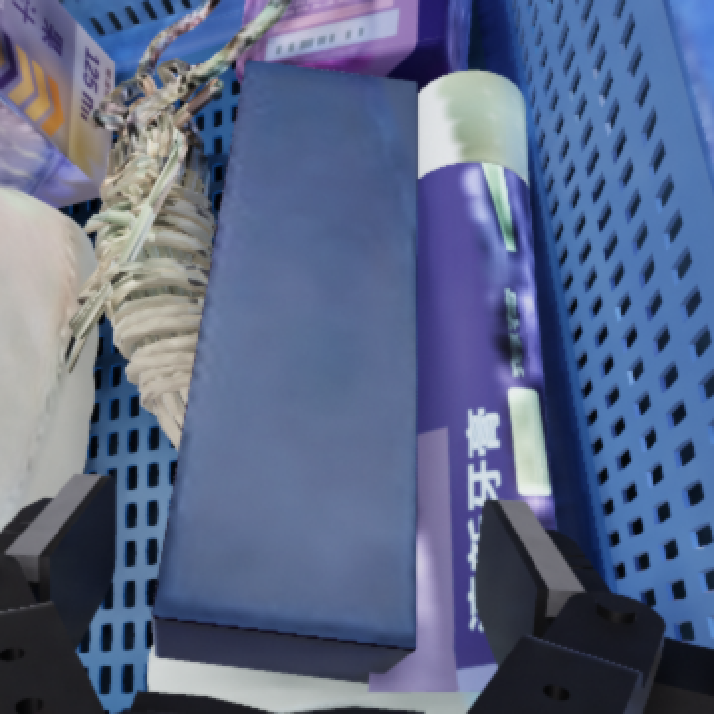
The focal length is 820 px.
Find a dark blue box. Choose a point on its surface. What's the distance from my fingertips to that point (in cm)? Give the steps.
Where the fingertips would meet: at (295, 535), depth ≈ 15.3 cm
Dark blue box: at (280, 395), depth ≈ 17.8 cm
Forward = object depth − fingertip depth = 17.8 − 15.3 = 2.5 cm
Right of the fingertips ≈ -0.3 cm
Down from the fingertips ≈ -2.5 cm
Straight-line distance = √(forward² + right² + down²) = √(2.5² + (-0.3)² + (-2.5)²) = 3.5 cm
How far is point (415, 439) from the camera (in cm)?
17.7
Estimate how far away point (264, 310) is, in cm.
19.0
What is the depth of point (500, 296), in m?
0.199
